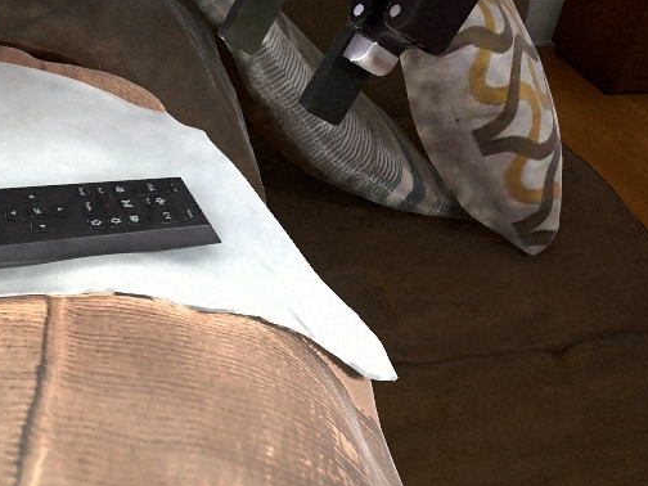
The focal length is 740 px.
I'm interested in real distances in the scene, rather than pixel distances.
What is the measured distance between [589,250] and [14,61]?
0.819m

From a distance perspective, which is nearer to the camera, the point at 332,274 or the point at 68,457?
the point at 68,457

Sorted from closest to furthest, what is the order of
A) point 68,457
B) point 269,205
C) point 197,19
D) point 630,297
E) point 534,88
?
1. point 68,457
2. point 197,19
3. point 534,88
4. point 630,297
5. point 269,205

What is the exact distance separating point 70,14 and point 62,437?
1.260ft

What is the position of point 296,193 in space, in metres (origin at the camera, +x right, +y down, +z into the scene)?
(-0.040, -0.072, 1.086)

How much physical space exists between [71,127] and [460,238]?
70.3 cm

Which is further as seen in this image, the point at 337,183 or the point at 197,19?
the point at 337,183

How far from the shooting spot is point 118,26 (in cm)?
57.4

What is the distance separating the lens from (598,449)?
76.6 centimetres

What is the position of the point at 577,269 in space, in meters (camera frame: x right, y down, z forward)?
(0.341, 0.035, 1.004)

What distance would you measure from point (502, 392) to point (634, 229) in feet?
1.375

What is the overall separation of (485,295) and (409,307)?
0.106 metres

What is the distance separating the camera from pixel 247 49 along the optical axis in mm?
366

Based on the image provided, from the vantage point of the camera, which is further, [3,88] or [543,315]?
[543,315]

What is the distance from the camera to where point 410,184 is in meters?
1.002

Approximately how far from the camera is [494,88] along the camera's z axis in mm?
860

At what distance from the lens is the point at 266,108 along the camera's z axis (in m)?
0.881

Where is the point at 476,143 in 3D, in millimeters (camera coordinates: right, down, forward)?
(186, -122, 909)

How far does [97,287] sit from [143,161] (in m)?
0.112

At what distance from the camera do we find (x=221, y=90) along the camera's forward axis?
0.750 meters

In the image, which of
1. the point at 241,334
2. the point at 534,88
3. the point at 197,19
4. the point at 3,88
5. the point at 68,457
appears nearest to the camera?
the point at 68,457

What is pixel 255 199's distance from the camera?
484 millimetres

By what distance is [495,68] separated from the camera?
84.7 centimetres
